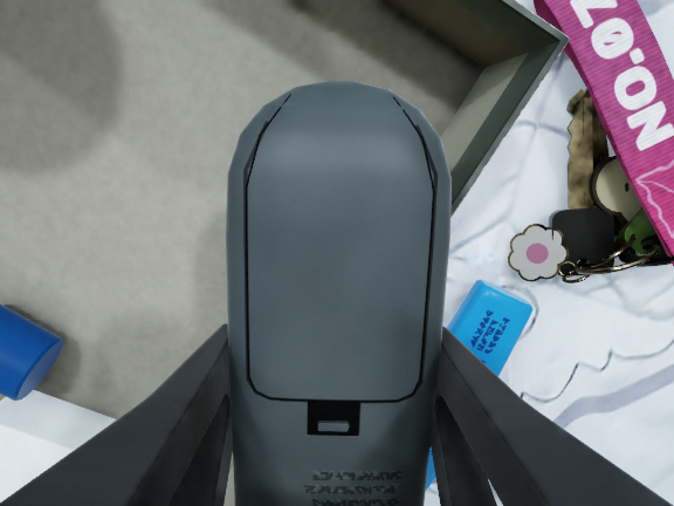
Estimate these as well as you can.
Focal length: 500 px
Prompt: Give me the range from the camera to the pink lanyard at [672, 211].
Response: ~14.9 centimeters

Prompt: Camera-wise, the surface at [580, 384] or the surface at [412, 383], which is closer?
Response: the surface at [412, 383]

Prompt: the dark grey rounded slab at [304, 411] or the surface at [598, 340] nearer to camera
Response: the dark grey rounded slab at [304, 411]

Prompt: Let me know the depth of the surface at [407, 362].
Response: ~9.5 centimeters

Prompt: If I'm looking through this camera, how far away is the surface at [550, 291]?
Response: ~18.7 centimeters

Prompt: Who is nearer to the camera, the surface at [440, 362] or the surface at [41, 458]?
Response: the surface at [440, 362]

